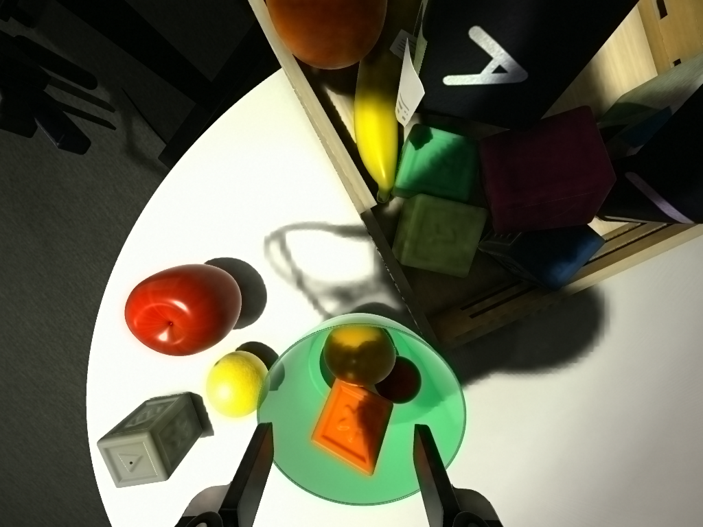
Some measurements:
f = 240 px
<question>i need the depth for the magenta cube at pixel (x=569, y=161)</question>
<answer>0.13m.</answer>
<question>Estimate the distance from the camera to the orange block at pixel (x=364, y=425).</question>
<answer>0.18m.</answer>
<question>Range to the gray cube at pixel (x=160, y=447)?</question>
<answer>0.22m.</answer>
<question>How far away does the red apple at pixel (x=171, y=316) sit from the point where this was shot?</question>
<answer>0.18m.</answer>
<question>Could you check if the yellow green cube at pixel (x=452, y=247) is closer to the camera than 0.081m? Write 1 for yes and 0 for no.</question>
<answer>0</answer>
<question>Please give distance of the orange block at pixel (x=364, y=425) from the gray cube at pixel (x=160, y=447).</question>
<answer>0.20m.</answer>
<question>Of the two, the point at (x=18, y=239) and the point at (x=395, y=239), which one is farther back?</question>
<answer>The point at (x=18, y=239).</answer>
